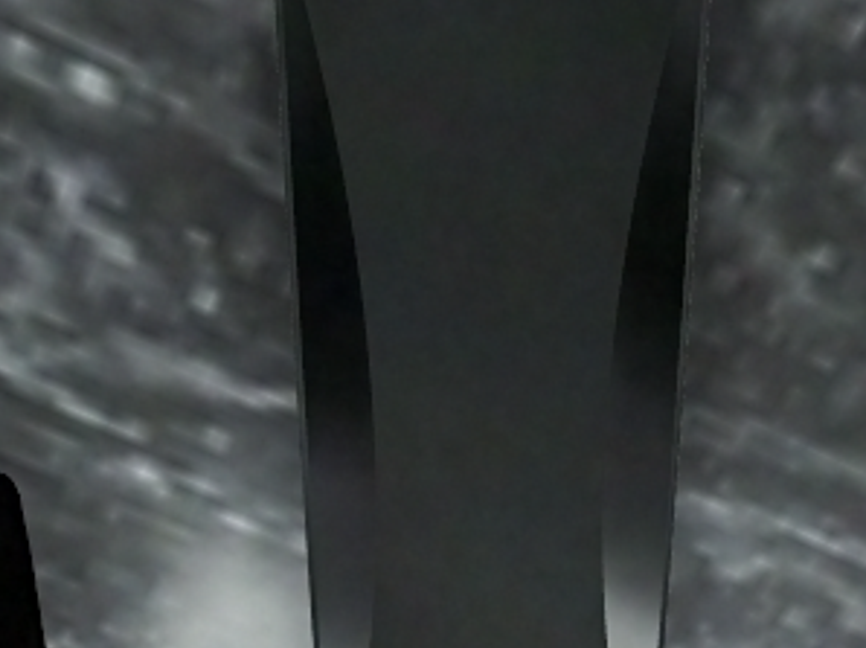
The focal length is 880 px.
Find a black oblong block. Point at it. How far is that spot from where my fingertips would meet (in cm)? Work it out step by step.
Where the fingertips would meet: at (515, 550), depth ≈ 7.6 cm
Black oblong block: at (480, 292), depth ≈ 9.6 cm
Ahead = object depth - fingertip depth = 9.6 - 7.6 = 2.0 cm
Right of the fingertips ≈ -0.3 cm
Down from the fingertips ≈ -2.4 cm
Straight-line distance = sqrt(ahead^2 + right^2 + down^2) = sqrt(2.0^2 + (-0.3)^2 + (-2.4)^2) = 3.1 cm
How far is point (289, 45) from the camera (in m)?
0.088
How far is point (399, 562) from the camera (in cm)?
10.5
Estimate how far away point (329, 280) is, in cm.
9.5
